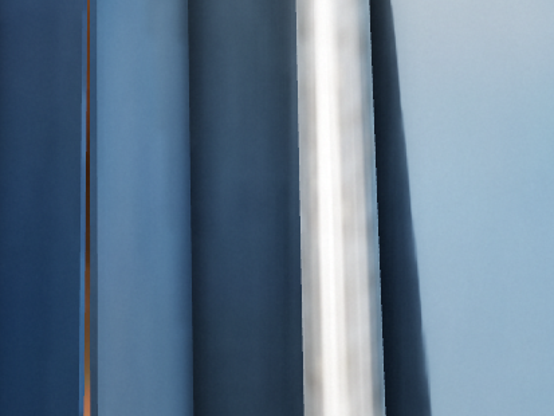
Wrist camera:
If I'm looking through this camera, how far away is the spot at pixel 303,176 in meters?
Around 0.152 m
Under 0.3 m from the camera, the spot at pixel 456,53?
Yep
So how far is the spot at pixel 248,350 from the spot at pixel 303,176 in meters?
Around 0.038 m
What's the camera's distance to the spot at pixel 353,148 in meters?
Around 0.150 m
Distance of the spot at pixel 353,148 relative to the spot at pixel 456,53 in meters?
Around 0.032 m
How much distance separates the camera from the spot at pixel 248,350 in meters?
Around 0.170 m
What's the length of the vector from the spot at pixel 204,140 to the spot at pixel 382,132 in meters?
Around 0.036 m
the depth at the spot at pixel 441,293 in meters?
Around 0.162 m
